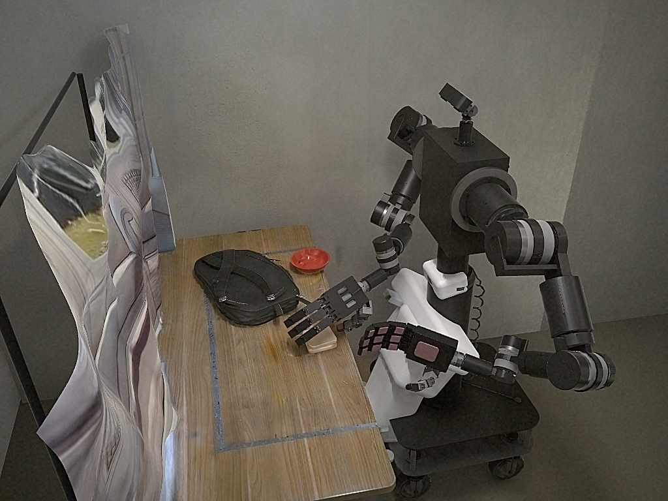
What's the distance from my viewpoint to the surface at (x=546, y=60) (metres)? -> approx. 2.66 metres
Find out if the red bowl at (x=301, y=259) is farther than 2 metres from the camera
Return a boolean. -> true
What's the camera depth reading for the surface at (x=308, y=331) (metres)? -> approx. 1.99 metres
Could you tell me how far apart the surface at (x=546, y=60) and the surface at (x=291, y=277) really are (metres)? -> approx. 1.48 metres
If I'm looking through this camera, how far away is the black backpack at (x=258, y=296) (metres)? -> approx. 2.25 metres
